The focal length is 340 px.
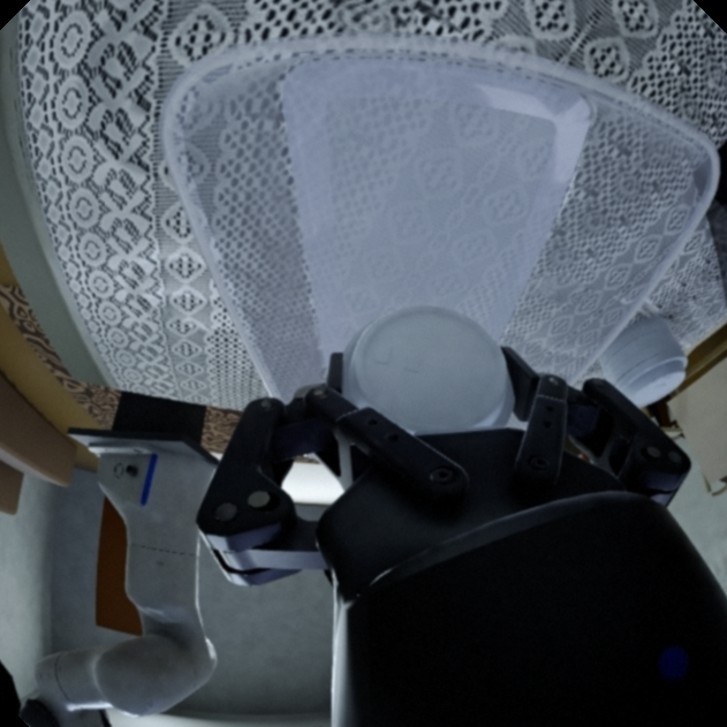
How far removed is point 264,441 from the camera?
0.310 ft

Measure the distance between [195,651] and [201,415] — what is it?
398mm

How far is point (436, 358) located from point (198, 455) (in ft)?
1.332

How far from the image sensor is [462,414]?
128 millimetres

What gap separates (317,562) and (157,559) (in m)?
0.428

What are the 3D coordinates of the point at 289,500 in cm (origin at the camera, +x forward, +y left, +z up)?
(7.3, 1.7, -3.2)

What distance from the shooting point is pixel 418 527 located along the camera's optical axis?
0.219ft

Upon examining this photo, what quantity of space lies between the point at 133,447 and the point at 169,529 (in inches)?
4.80

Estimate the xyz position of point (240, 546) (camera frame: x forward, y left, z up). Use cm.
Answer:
(6.6, 2.8, -4.2)

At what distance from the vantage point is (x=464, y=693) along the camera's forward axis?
0.022 metres

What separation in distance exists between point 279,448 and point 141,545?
410mm

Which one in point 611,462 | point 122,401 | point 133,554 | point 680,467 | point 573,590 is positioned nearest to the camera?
point 573,590

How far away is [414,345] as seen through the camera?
0.483ft

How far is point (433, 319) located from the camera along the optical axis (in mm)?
155

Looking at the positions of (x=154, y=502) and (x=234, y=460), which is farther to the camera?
(x=154, y=502)

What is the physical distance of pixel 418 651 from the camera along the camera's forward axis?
0.096 ft

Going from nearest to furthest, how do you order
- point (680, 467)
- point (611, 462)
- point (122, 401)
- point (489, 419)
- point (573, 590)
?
point (573, 590) < point (680, 467) < point (611, 462) < point (489, 419) < point (122, 401)

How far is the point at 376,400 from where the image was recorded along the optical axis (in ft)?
0.432

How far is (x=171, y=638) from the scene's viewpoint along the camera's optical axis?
1.031 ft

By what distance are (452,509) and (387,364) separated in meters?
0.080

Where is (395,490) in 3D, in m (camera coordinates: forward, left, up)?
(0.077, -0.008, -0.030)

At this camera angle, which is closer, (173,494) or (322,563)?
(322,563)
